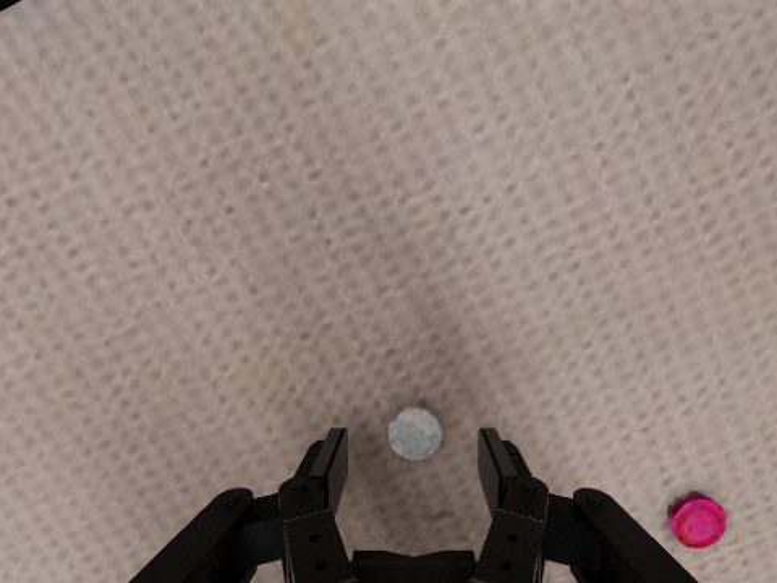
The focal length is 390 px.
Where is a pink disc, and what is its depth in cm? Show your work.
Location: (700, 525)
Edges: (678, 502), (717, 541)
Size in the image = sqrt((717 - 678)^2 + (541 - 502)^2) = 55 px
Actual size ≈ 3.0 cm
Distance from the camera = focal length * actual size / size in the image = 390 * 3.0 / 55 = 21.3 cm
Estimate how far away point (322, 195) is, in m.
0.189
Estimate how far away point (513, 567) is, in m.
0.086
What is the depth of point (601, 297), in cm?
19.6
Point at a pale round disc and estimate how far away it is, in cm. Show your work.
Location: (423, 436)
Edges: (388, 433), (441, 433)
Size in the image = 441 - 388 = 53 px
Actual size ≈ 2.7 cm
Distance from the camera = focal length * actual size / size in the image = 390 * 2.7 / 53 = 19.9 cm
